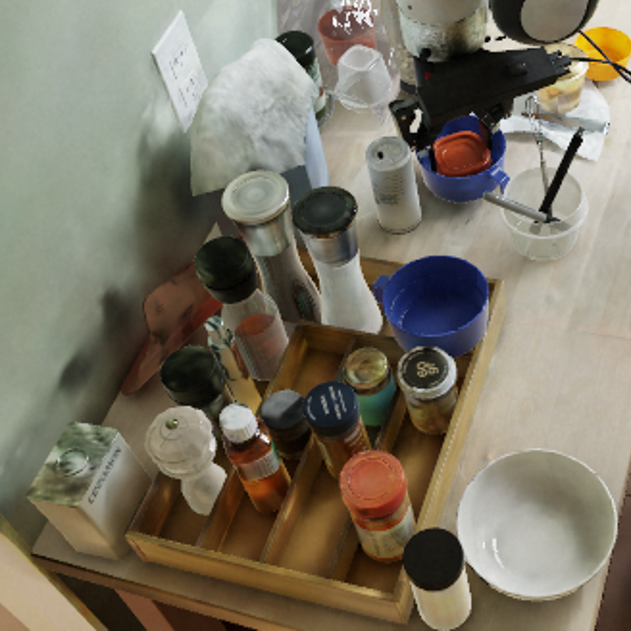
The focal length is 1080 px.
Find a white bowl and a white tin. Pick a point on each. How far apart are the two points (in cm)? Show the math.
White bowl: at (526, 533), depth ≈ 100.1 cm
White tin: at (100, 464), depth ≈ 95.3 cm
Gap across the image ≈ 38.2 cm
Depth gap = 100.1 − 95.3 = 4.8 cm
Distance = √(gap across the image² + depth gap²) = √(38.2² + 4.8²) = 38.5 cm
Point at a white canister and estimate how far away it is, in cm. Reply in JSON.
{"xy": [395, 189], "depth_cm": 118.8}
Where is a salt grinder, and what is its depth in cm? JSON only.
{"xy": [354, 302], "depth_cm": 109.8}
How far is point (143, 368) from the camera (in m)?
1.09
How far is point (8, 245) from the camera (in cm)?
92.0
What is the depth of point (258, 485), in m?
0.98
